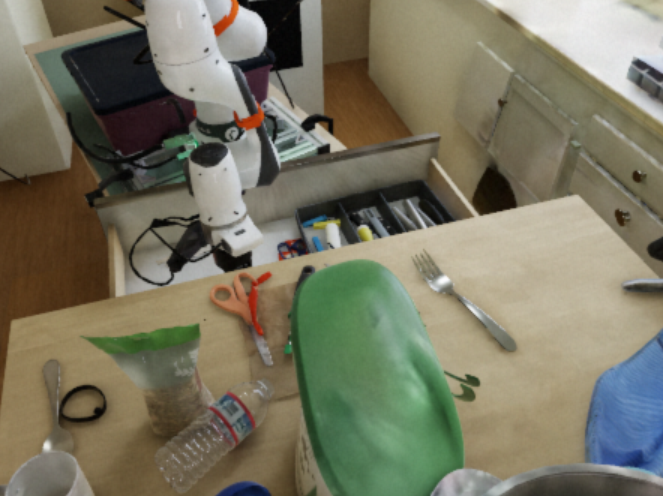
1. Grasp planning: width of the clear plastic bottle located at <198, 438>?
Close to 5.7 cm.
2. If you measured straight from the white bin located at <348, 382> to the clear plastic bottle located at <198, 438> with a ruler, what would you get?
I get 25.6 cm.
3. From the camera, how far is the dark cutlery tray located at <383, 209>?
About 141.4 cm from the camera.
